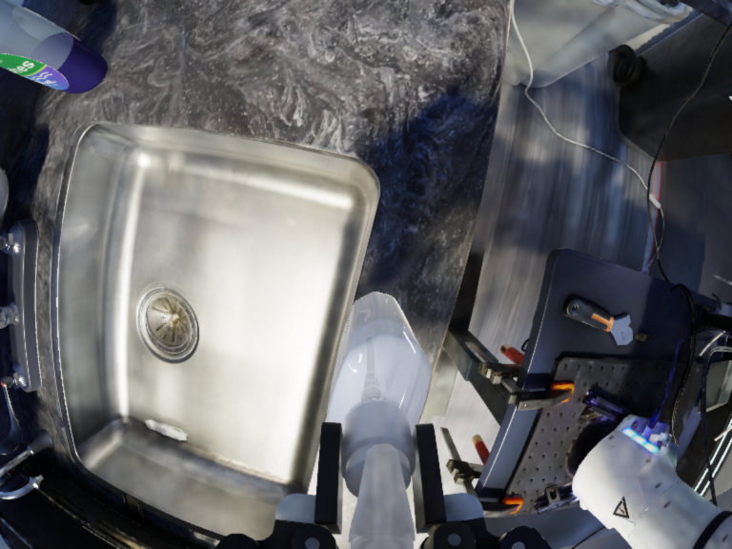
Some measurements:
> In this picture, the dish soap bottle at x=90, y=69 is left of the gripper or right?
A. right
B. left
B. left
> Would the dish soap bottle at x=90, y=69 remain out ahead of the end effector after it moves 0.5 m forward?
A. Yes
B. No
B. No
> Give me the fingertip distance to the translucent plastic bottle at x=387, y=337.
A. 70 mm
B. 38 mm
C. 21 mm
B. 38 mm
